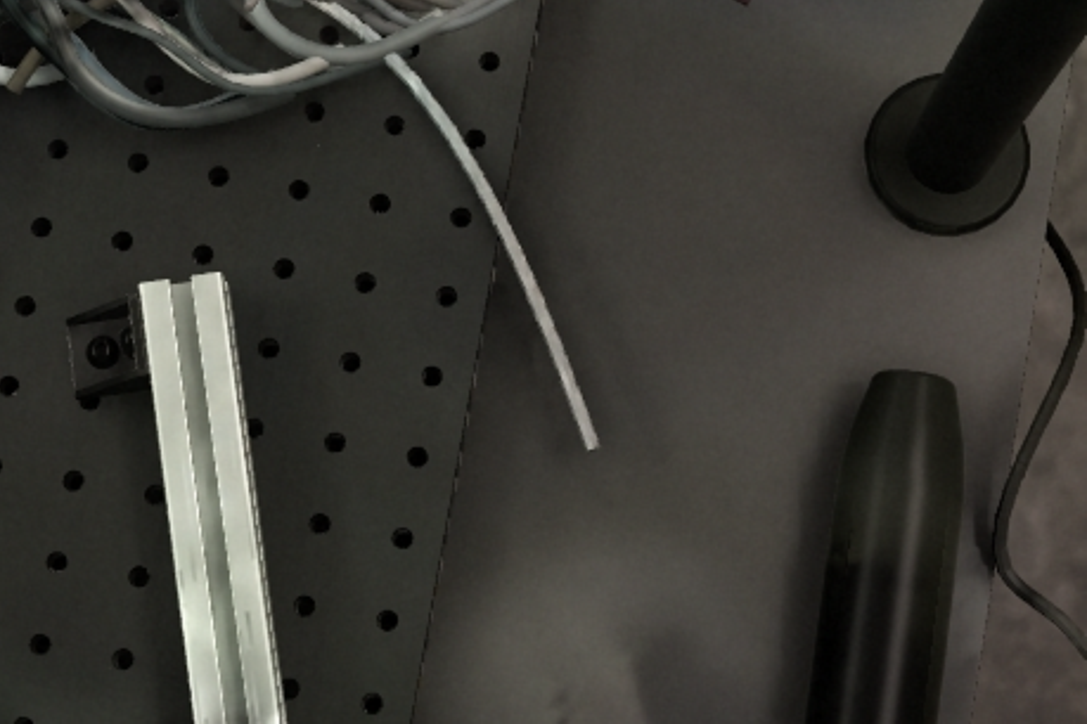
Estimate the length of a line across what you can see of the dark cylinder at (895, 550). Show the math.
Physical span ~ 3.8 cm
Edges: (829, 542), (956, 559)
Span in the image = sqrt((956 - 829)**2 + (559 - 542)**2) = 128 px
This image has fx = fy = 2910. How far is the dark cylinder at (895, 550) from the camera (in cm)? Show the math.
Distance from the camera = focal length * physical span / span in the image = 2910 * 3.8 / 128 = 86.4 cm
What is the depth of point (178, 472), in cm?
86.0
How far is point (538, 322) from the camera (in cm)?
88.9
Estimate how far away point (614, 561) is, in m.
0.895
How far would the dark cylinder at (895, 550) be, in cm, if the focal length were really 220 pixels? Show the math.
Distance from the camera = focal length * physical span / span in the image = 220 * 3.8 / 128 = 6.5 cm
